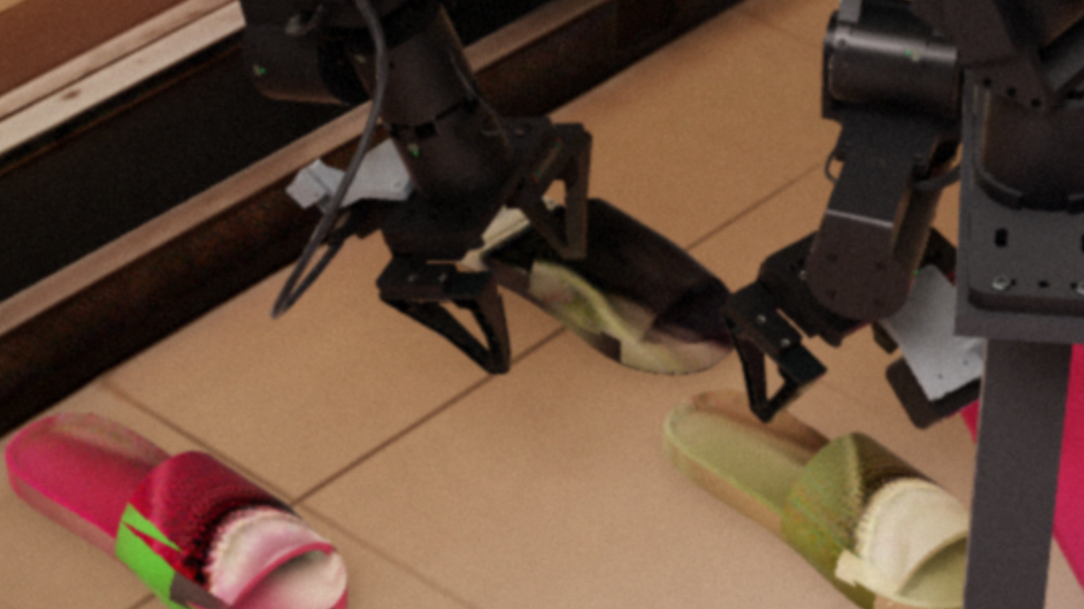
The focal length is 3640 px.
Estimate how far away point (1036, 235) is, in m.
1.715
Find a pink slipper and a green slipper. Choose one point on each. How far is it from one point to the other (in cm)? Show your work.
Pink slipper: pixel (247, 577), depth: about 203.9 cm
Green slipper: pixel (872, 500), depth: about 210.2 cm
Offset across the image: about 35.2 cm
Depth offset = 210.2 - 203.9 = 6.3 cm
Straight-line distance = sqrt(offset across the image^2 + depth offset^2) = sqrt(35.2^2 + 6.3^2) = 35.8 cm
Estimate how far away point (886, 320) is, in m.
1.996
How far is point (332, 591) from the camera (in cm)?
206.8
